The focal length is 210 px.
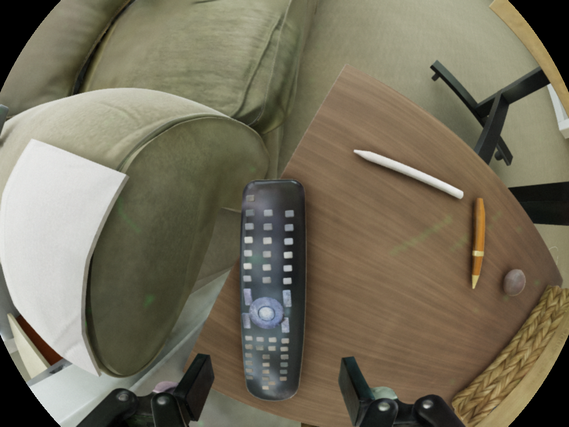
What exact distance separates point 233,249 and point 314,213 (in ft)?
2.114

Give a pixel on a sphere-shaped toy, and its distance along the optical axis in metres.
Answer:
(517, 276), 0.142 metres

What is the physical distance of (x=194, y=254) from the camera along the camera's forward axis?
0.732ft

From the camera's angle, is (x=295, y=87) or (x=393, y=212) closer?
(x=393, y=212)

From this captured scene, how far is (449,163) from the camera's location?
174 mm

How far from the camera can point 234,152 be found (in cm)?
27.2

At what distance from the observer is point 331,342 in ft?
0.579

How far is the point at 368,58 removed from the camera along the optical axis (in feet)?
2.496

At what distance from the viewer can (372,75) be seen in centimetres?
75.9

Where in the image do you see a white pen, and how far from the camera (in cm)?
(378,160), 17.0 cm

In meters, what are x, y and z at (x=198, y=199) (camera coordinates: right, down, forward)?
(-0.087, -0.014, 0.204)

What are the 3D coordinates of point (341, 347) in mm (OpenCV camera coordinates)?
(56, 131, 176)

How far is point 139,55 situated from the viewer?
0.336 metres

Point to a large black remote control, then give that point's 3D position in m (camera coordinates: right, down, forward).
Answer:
(279, 332), at (-0.004, 0.096, 0.154)

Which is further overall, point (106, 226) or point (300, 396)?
point (300, 396)

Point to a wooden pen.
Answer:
[477, 249]

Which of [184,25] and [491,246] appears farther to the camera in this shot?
[184,25]

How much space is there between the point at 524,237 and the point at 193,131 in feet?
1.466

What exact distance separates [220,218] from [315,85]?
25.99 inches

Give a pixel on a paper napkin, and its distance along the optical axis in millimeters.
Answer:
[43,201], 62 millimeters

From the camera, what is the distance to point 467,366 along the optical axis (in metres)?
0.167

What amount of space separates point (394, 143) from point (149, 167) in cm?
20.6
